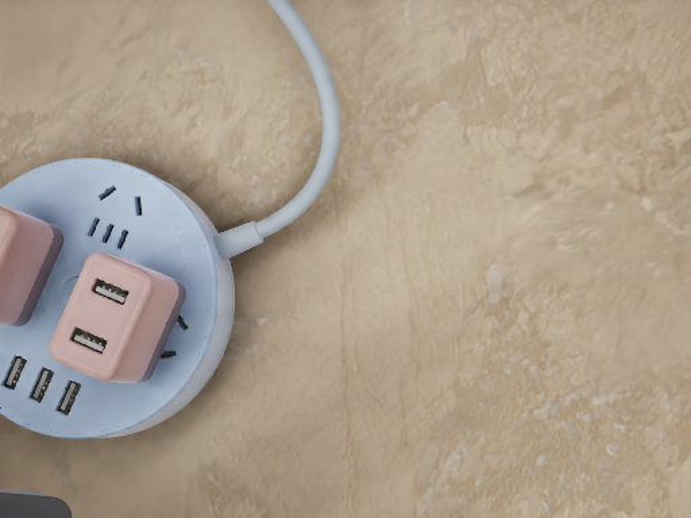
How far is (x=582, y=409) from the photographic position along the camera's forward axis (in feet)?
1.402

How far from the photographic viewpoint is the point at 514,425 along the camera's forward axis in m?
0.430

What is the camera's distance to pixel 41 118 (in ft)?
1.532

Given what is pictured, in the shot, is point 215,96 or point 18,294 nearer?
point 18,294

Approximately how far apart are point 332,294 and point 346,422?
5.1 centimetres

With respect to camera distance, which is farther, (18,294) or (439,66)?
(439,66)

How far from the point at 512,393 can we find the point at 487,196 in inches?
3.08

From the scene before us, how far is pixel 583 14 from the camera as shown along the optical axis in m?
0.445

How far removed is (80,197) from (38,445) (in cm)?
10.4

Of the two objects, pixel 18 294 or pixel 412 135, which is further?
pixel 412 135

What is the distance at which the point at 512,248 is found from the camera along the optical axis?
0.438 m

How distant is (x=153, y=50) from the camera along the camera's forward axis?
1.524 feet

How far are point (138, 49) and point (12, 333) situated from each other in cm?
12.9

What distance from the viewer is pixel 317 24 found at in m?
0.457

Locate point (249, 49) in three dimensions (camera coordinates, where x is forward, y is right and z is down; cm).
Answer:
(46.0, -4.0, -8.7)

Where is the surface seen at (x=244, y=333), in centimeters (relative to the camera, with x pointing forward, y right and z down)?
(44.6, -4.0, 3.0)

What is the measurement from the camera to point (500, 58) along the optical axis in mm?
447
